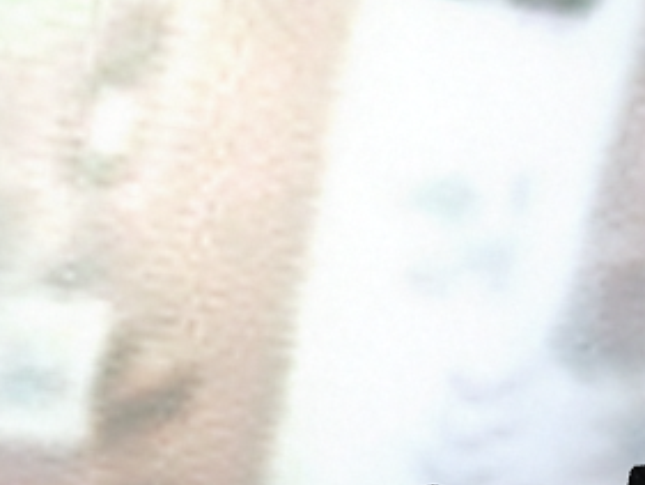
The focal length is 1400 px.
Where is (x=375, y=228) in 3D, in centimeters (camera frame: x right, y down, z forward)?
(0.7, -0.2, 20.0)

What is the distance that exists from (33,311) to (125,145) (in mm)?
28

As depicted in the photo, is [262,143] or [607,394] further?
[607,394]

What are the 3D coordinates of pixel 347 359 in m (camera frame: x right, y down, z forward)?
(0.004, 0.017, 0.207)

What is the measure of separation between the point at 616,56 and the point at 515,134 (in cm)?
1.7

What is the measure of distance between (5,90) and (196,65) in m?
0.026

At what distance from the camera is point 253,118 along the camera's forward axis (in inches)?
7.57

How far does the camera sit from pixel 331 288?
0.203m

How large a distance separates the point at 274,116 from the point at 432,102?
22 millimetres

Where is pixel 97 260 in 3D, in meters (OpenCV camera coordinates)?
(-0.032, 0.003, 0.197)

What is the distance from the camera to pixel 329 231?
7.86 inches

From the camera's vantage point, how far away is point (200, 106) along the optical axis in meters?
0.191

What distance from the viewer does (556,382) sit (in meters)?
0.213

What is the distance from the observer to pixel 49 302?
0.198 m

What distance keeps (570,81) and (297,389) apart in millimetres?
60

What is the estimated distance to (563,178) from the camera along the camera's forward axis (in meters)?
0.201

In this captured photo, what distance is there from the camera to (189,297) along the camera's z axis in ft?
0.659

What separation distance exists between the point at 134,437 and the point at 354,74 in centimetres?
6.3

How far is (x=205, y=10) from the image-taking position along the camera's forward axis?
0.610 ft
